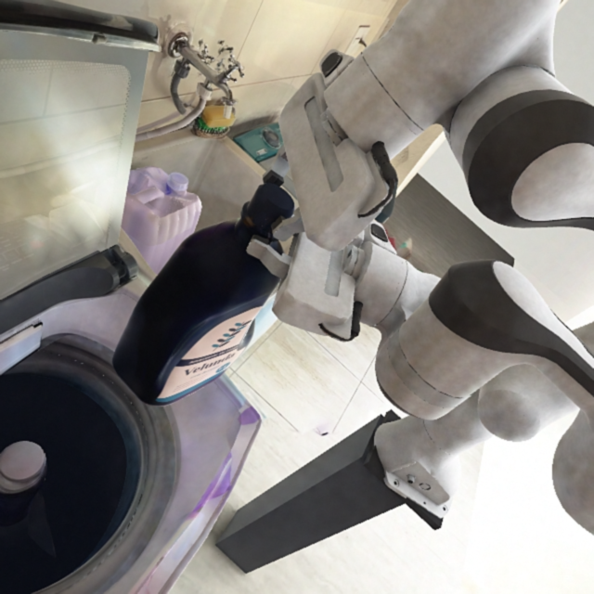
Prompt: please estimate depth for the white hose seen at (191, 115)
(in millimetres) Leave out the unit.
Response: 977

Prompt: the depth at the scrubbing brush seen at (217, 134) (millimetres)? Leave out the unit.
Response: 1228

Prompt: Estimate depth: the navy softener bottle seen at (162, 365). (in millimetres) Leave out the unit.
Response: 558

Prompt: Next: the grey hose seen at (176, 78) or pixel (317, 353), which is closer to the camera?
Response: grey hose seen at (176, 78)

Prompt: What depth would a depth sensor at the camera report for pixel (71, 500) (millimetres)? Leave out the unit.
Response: 1130

